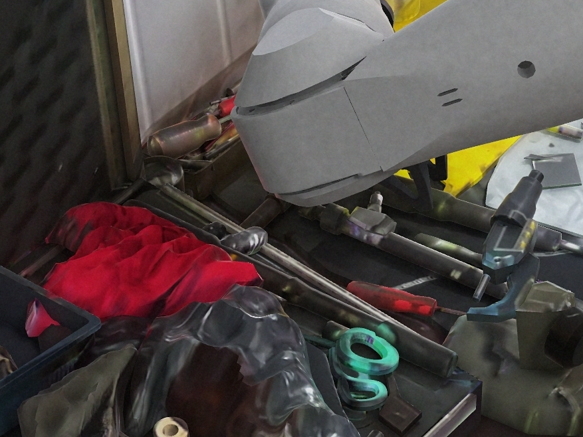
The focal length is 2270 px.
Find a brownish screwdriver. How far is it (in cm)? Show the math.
Pixel: (165, 139)
Endpoints: (148, 151), (220, 125)
Span in the image = √((220 - 148)² + (151 - 125)²) = 77 px
Actual span ≈ 7.0 cm
Distance = focal length × actual span / span in the image = 2270 × 7.0 / 77 = 206.4 cm
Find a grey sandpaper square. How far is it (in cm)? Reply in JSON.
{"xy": [567, 169], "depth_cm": 203.4}
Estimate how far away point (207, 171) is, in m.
2.02
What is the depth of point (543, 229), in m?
1.97
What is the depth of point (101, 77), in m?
1.90
